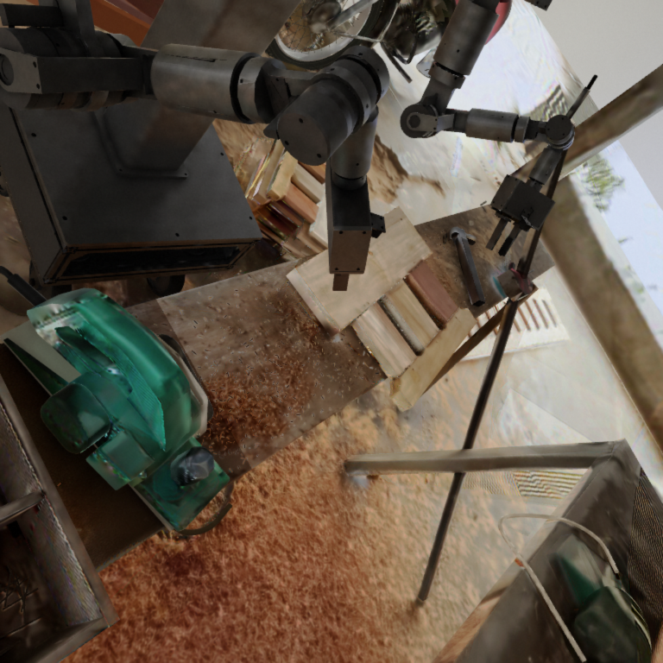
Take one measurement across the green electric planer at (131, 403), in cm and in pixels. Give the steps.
Actual size ≈ 32.1 cm
Edge pixels: (30, 320), (227, 483)
Apparent size = √((227 - 30)² + (483 - 320)²) = 256 px
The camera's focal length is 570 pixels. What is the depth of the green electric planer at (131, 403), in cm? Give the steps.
Distance from the camera = focal length · actual size / apparent size = 570 · 32.1 / 256 = 71.5 cm
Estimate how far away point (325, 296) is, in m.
1.068
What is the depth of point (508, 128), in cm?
135.7
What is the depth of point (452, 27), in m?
1.276
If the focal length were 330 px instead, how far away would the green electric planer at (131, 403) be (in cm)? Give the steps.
Distance from the camera = focal length · actual size / apparent size = 330 · 32.1 / 256 = 41.4 cm
